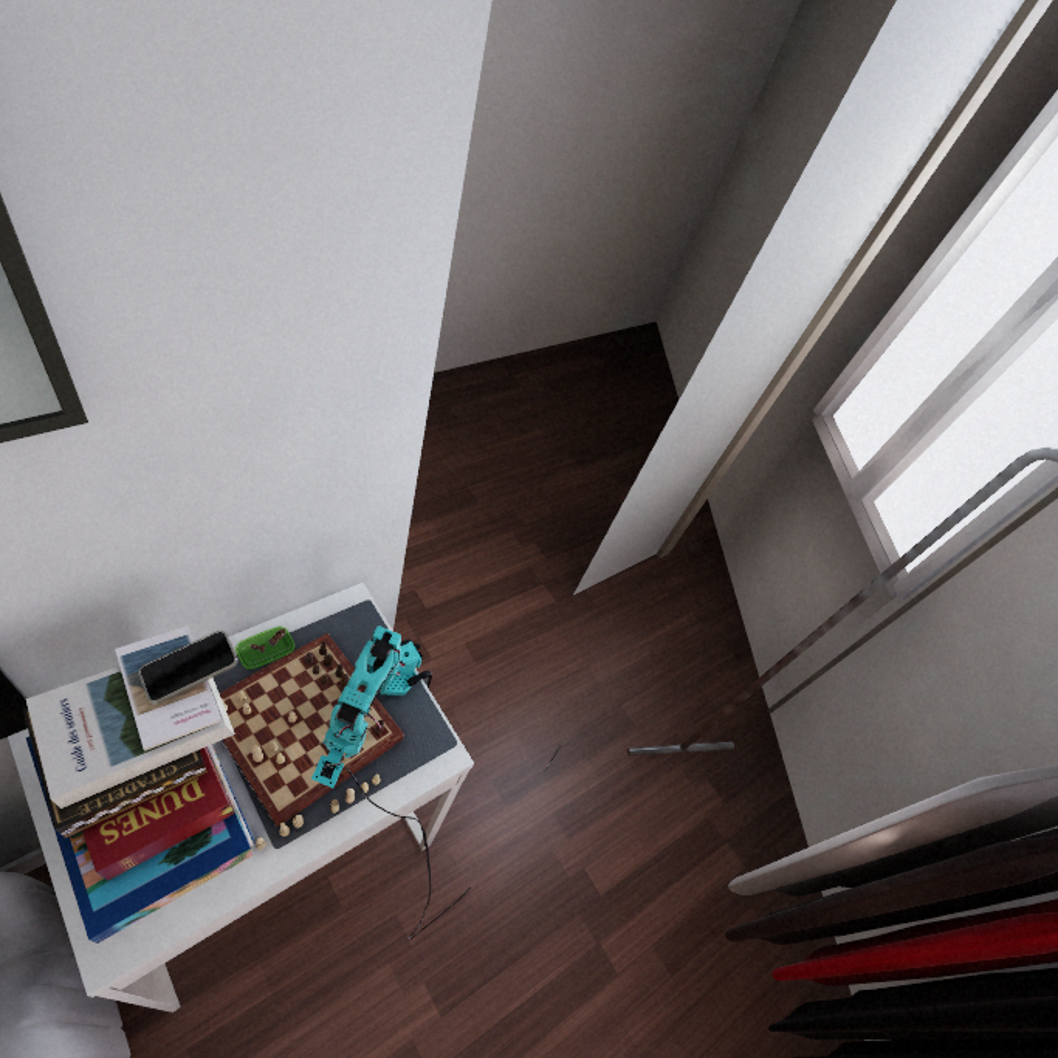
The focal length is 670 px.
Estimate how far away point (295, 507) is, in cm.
124.9
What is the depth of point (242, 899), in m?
1.181
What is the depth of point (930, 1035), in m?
1.223
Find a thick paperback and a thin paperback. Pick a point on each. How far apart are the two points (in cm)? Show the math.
Thick paperback: pixel (103, 724), depth ≈ 99.7 cm
Thin paperback: pixel (189, 719), depth ≈ 101.9 cm
Gap across the image ≈ 11.8 cm
Depth gap = 101.9 - 99.7 = 2.2 cm
Straight-line distance = sqrt(gap across the image^2 + depth gap^2) = sqrt(11.8^2 + 2.2^2) = 12.0 cm
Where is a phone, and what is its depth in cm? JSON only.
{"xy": [220, 654], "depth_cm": 106.0}
